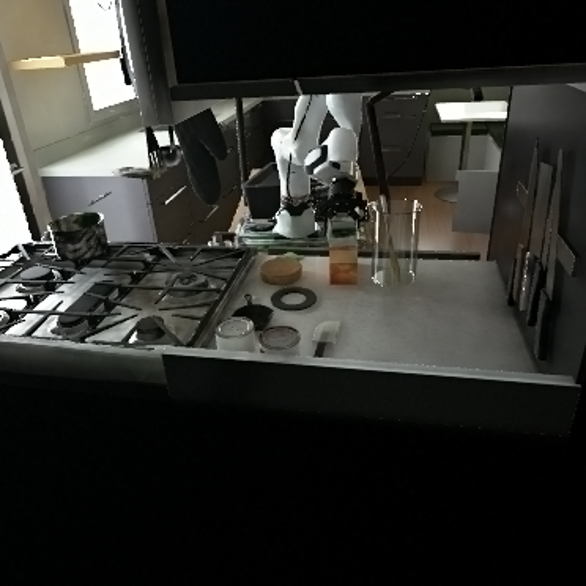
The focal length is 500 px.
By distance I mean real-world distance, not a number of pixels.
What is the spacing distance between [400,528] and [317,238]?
1.135 meters

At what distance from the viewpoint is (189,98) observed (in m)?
0.667

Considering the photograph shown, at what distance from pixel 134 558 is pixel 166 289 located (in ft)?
2.278

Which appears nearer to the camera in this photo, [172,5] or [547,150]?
[172,5]

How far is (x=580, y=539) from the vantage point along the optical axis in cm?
96.6

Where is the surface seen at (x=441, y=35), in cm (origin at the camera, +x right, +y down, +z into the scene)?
(18.0, -31.4, 60.8)

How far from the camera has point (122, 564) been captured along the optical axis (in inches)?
51.55

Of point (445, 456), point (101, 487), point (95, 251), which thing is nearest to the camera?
point (445, 456)

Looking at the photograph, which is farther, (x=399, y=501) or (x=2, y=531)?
(x=2, y=531)

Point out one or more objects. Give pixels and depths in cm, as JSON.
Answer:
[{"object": "metal pot", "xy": [66, 238], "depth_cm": 138.3}, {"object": "brown round lid", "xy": [273, 276], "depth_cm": 131.0}]

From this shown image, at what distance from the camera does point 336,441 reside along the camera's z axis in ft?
3.040

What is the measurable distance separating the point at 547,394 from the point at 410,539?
430 millimetres

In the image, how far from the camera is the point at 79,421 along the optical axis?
106.8cm

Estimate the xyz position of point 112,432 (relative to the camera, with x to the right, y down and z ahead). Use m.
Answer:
(-0.388, 0.298, 1.065)

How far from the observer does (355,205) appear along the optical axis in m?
1.408

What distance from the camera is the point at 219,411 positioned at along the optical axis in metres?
0.944

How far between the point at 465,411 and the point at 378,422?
14.5cm

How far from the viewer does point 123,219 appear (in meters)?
2.672
